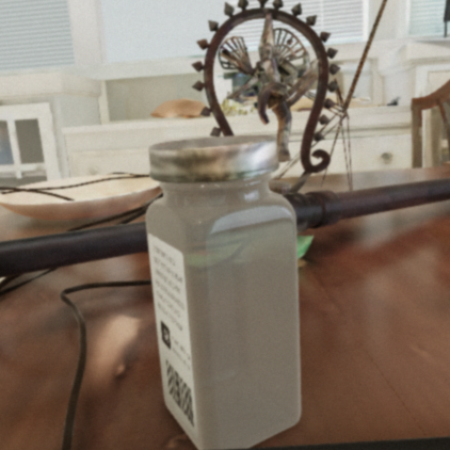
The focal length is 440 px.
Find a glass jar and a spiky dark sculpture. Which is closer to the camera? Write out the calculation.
Glass jar: pixel (243, 296), depth ≈ 14.3 cm
Spiky dark sculpture: pixel (268, 73), depth ≈ 42.2 cm
Depths: 14.3 < 42.2
Answer: glass jar
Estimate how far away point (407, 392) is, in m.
0.182
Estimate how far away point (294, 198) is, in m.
0.334
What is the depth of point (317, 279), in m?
0.305
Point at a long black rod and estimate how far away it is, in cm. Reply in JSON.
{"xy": [121, 240], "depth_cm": 25.9}
